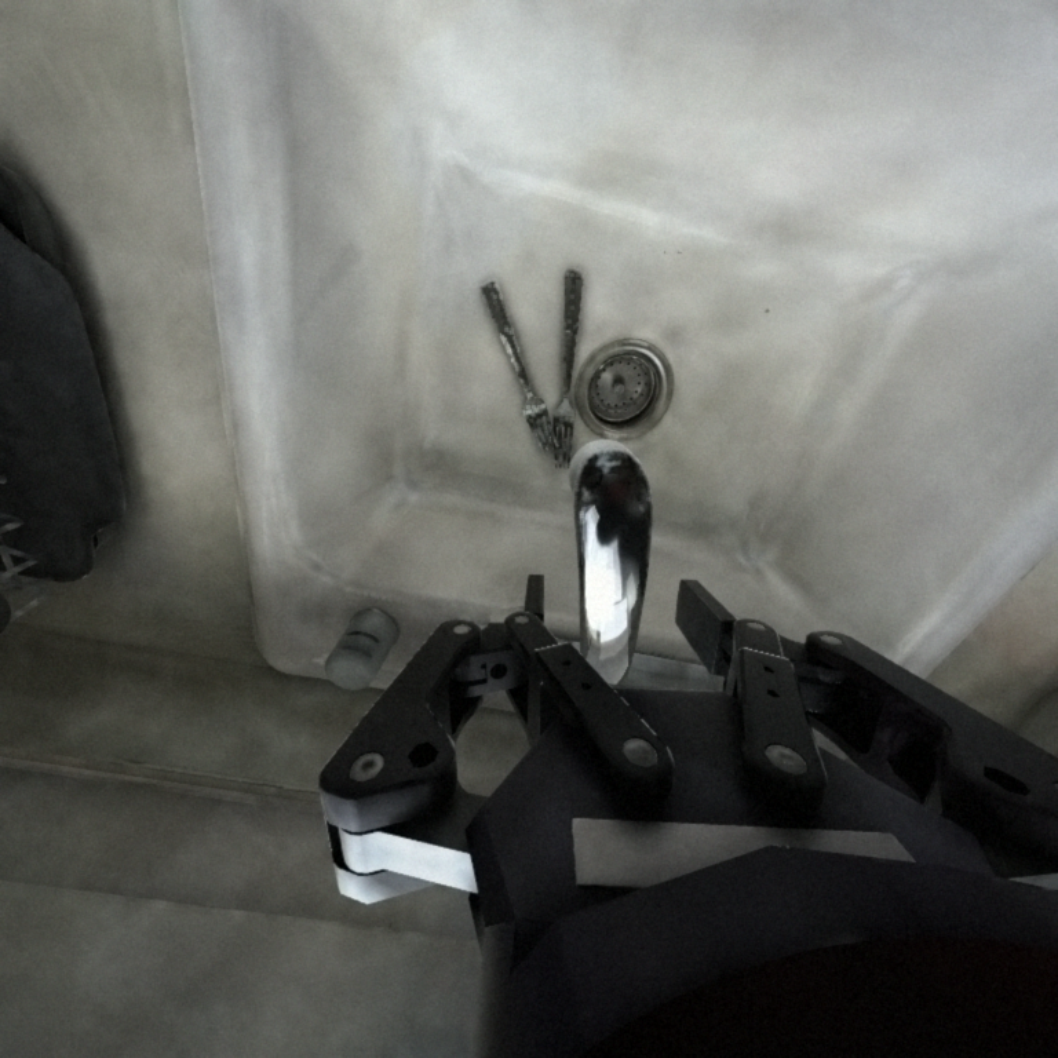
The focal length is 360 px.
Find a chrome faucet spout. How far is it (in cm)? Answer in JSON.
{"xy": [615, 616], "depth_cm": 14.4}
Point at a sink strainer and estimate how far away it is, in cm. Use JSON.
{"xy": [615, 394], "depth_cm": 46.7}
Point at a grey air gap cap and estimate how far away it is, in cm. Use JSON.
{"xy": [372, 630], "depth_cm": 30.6}
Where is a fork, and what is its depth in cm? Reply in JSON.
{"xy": [533, 408], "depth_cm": 43.3}
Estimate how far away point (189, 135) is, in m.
0.202
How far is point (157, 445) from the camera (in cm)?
27.8
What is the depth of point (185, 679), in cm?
36.8
